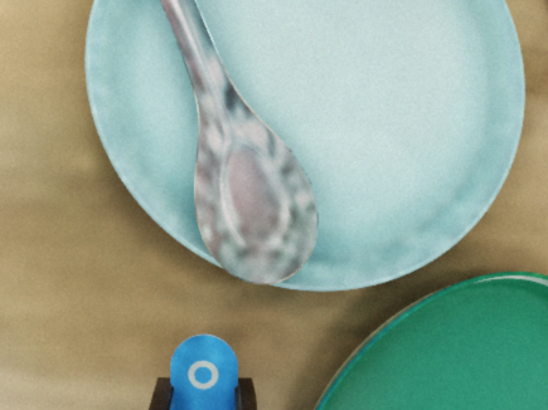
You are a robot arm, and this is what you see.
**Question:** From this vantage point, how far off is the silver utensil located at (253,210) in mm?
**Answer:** approximately 181 mm

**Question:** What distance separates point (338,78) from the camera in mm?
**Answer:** approximately 195 mm

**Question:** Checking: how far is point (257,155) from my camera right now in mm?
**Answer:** approximately 185 mm

